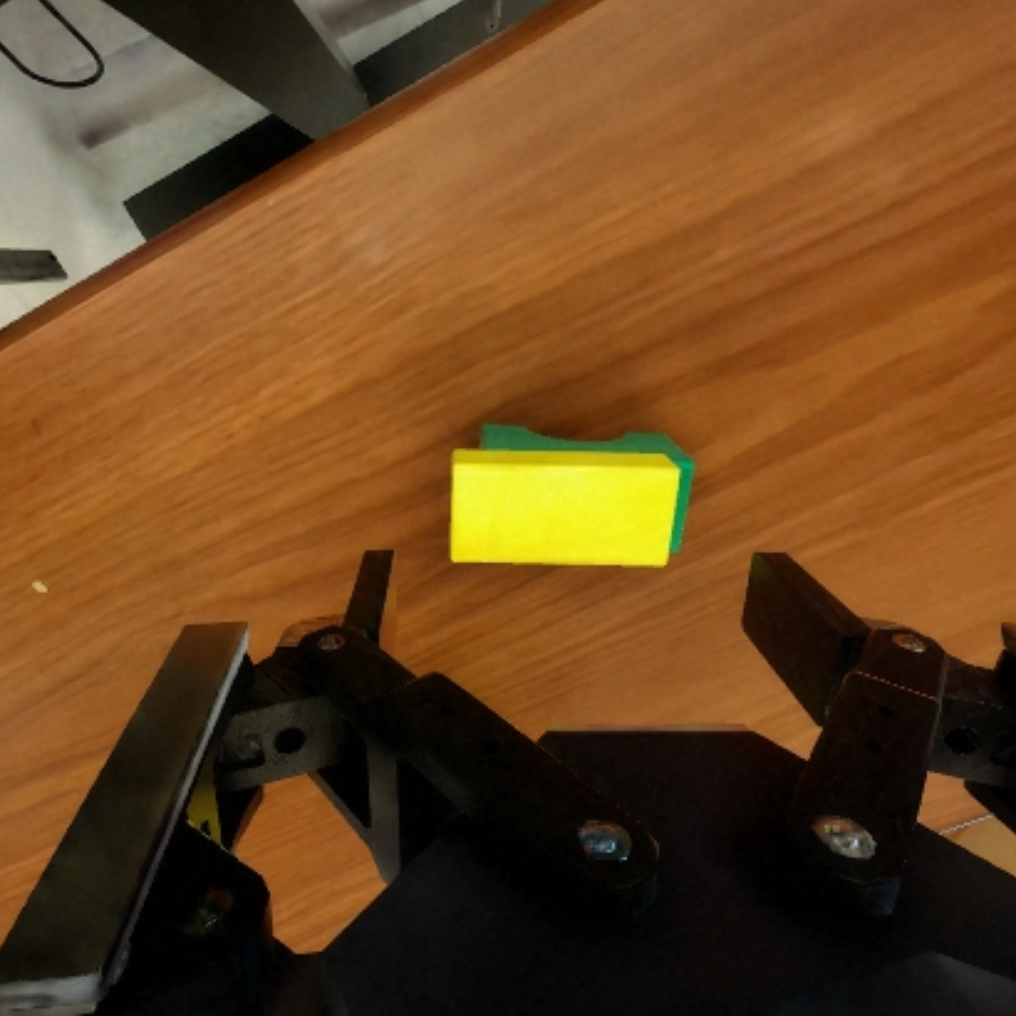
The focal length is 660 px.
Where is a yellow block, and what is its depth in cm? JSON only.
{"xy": [548, 484], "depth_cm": 17.5}
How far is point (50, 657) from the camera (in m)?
0.246
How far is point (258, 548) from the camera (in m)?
0.231
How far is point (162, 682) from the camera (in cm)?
9.5
